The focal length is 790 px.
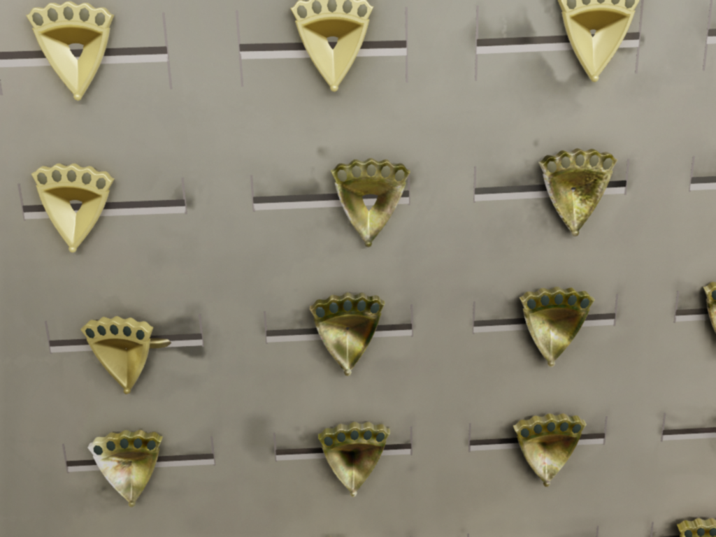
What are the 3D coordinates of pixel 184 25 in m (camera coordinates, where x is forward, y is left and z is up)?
(0.092, 0.020, 0.028)

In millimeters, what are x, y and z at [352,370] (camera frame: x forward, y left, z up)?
(108, 1, -14)

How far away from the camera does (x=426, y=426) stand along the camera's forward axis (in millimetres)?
112

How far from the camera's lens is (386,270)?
0.104 metres

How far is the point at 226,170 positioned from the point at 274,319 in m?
0.021

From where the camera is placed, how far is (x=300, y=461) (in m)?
0.112

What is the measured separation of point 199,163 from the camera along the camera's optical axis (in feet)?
0.321

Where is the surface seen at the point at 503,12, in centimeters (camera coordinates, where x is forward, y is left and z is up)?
(9.4, -1.7, 3.0)

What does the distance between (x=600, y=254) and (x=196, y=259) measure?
5.3 cm

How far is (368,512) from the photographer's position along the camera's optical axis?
0.381 feet

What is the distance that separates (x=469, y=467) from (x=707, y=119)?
0.186 ft

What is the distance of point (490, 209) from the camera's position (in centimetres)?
10.2

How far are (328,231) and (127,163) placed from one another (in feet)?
0.086

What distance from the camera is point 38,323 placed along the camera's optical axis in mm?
103

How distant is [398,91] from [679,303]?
0.048 meters

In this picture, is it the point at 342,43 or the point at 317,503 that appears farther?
the point at 317,503

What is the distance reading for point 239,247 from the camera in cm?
10.2

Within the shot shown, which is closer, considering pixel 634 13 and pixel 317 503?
pixel 634 13

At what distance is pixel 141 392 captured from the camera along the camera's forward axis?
0.353 ft

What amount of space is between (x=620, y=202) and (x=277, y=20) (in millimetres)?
49
